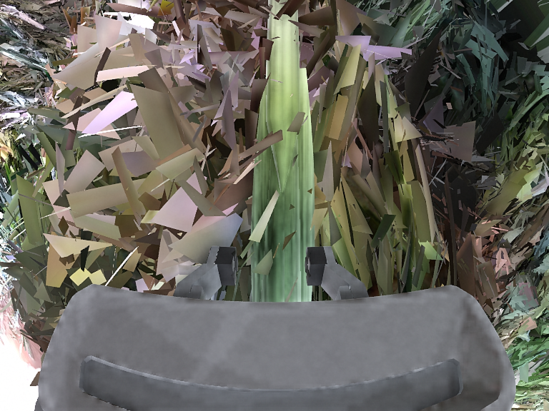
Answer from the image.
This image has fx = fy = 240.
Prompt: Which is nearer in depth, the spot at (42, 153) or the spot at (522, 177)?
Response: the spot at (522, 177)

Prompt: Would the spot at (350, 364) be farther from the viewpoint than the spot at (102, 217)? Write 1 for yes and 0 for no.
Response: 0

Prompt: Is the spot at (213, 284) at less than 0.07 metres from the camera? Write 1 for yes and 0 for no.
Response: 0

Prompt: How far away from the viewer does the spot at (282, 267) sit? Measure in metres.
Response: approx. 0.161 metres

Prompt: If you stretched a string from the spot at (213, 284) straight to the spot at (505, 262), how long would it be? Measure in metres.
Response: approx. 0.208 metres

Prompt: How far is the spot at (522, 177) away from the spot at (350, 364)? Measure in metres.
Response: approx. 0.202 metres

